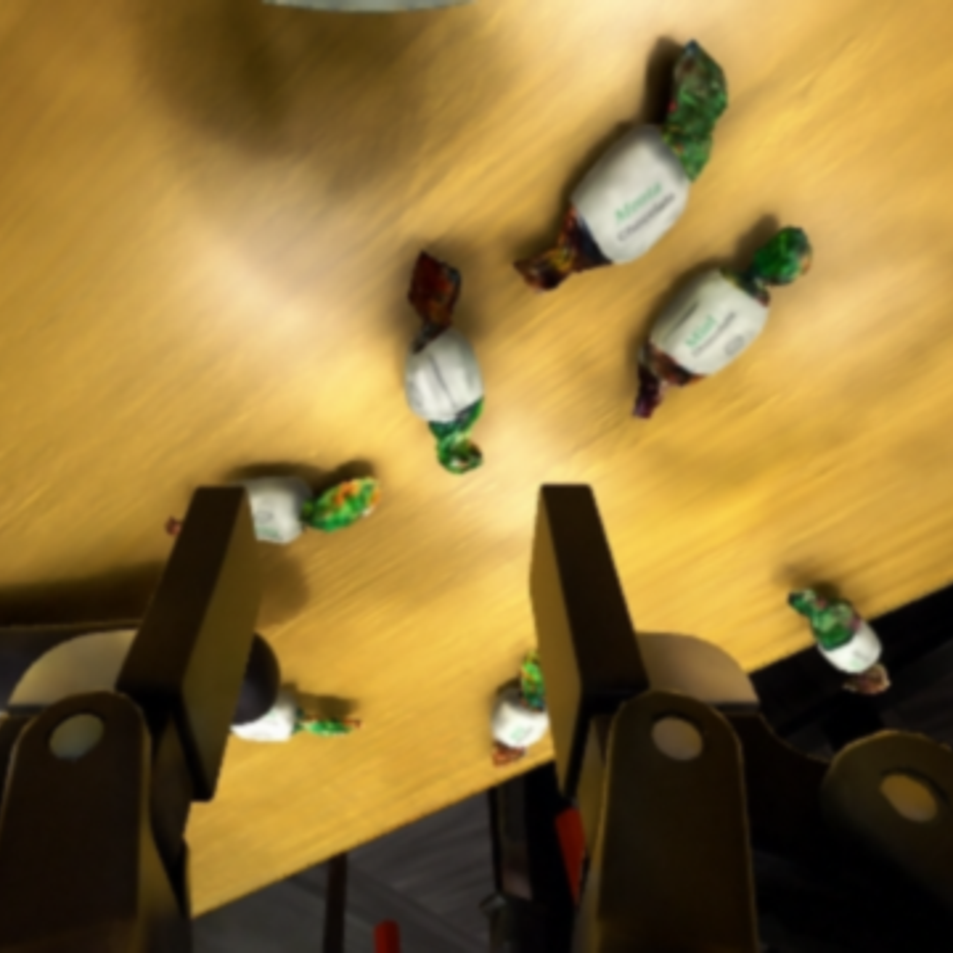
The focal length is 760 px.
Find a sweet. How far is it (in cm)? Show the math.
Position in the image: (432, 398)
Edges: (444, 264), (444, 468)
Apparent size = 468 − 264 = 204 px
True size ≈ 5.3 cm
Depth = focal length × true size / apparent size = 760 × 5.3 / 204 = 19.7 cm
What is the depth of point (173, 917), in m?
0.071
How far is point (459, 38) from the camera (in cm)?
15.7
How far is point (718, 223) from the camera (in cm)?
18.0
